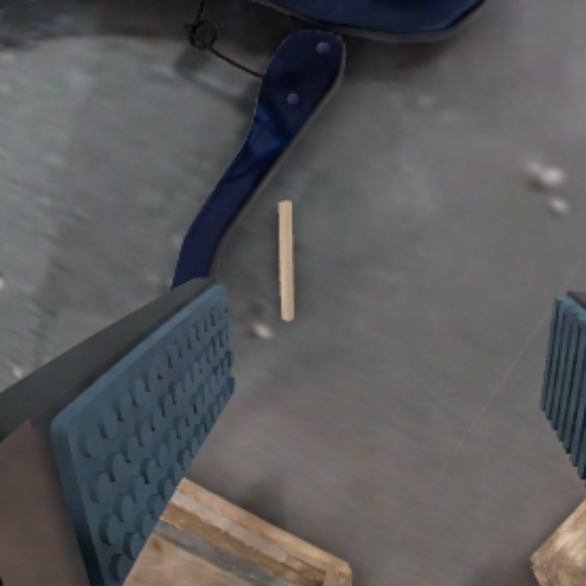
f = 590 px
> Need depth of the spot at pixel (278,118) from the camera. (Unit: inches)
Somewhere near 7.5 inches.
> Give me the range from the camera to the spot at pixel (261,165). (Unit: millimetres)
Approximately 195 millimetres.
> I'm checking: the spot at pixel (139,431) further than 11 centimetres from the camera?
no
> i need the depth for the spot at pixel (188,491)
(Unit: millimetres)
241 millimetres or so.
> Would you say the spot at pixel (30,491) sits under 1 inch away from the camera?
no
